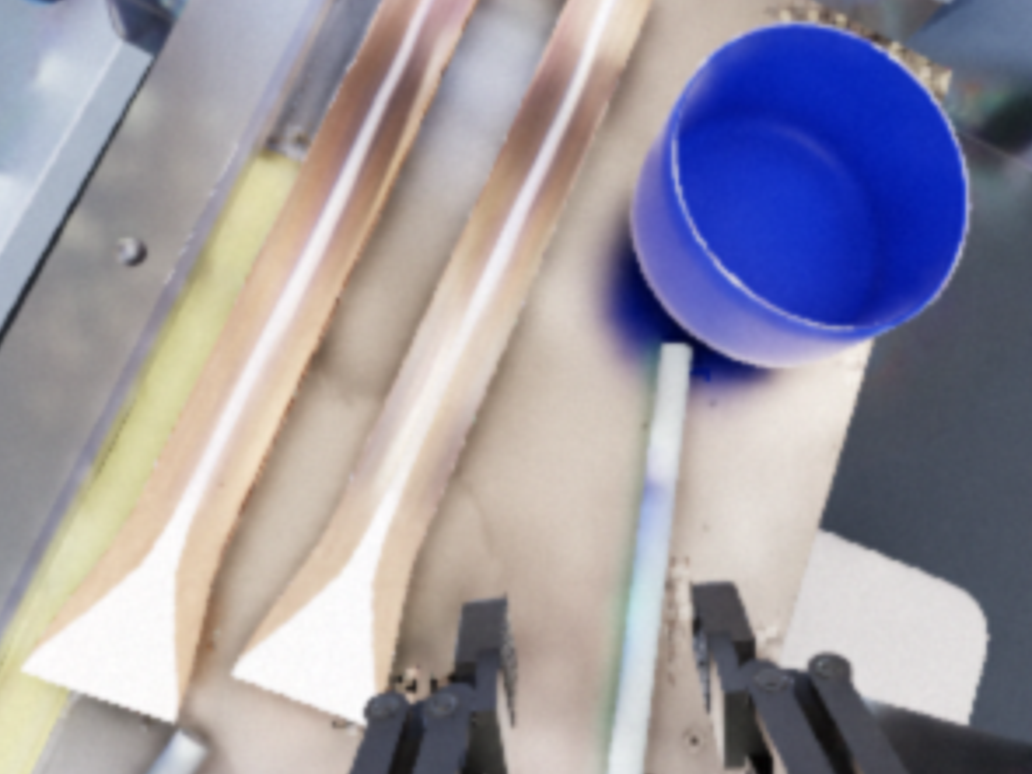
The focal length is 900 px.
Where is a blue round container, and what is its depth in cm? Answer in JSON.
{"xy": [774, 141], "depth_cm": 39.5}
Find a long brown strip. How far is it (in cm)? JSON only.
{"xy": [229, 418], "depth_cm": 32.1}
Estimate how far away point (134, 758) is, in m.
0.31
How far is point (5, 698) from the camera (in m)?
0.30
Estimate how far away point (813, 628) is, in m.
1.00
